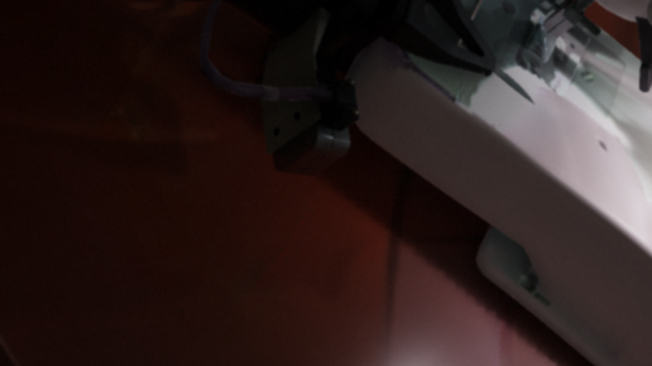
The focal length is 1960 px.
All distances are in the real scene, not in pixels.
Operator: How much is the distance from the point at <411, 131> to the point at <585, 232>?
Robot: About 117mm
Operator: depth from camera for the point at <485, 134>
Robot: About 1102mm
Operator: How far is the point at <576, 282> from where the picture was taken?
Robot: About 1161mm
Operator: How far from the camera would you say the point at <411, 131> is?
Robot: About 1119mm
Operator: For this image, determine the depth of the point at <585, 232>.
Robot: About 1129mm
